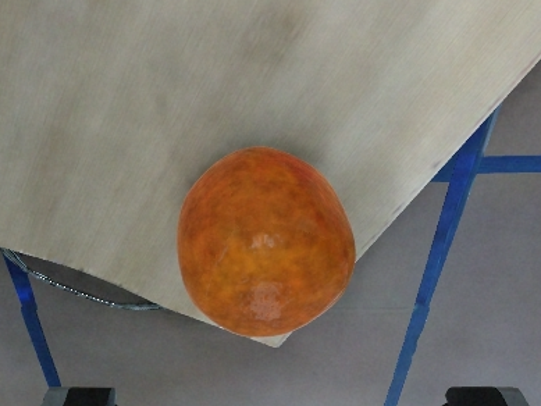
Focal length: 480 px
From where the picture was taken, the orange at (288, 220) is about 16.3 centimeters away.
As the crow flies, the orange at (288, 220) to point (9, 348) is 24.1 centimeters.
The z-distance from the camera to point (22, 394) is 32.5 centimeters.
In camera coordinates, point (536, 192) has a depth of 25.9 centimeters.
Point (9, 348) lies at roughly 29.8 centimeters from the camera.
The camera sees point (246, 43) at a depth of 18.7 centimeters.
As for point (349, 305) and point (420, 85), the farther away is point (349, 305).
